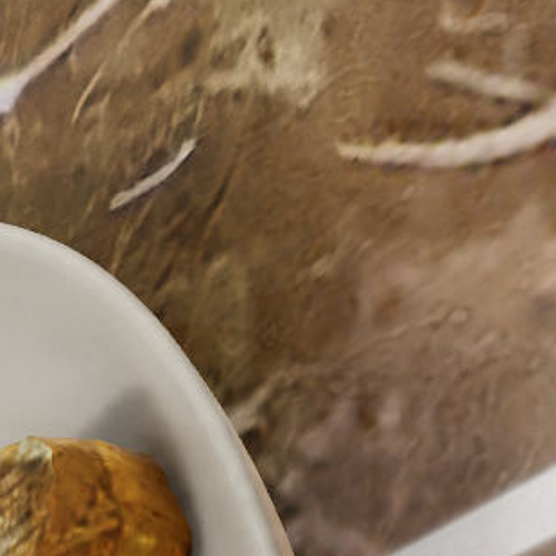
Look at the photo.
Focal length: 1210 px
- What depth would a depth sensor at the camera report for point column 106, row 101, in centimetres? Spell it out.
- twenty-nine centimetres
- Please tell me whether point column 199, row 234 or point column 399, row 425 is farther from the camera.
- point column 199, row 234
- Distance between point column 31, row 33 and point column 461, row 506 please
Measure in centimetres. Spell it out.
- eighteen centimetres
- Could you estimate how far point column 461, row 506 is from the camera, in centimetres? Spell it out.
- nineteen centimetres
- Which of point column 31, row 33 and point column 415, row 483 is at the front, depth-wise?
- point column 415, row 483
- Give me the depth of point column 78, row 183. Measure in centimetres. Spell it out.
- twenty-eight centimetres
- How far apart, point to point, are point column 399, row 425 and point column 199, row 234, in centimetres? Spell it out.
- seven centimetres
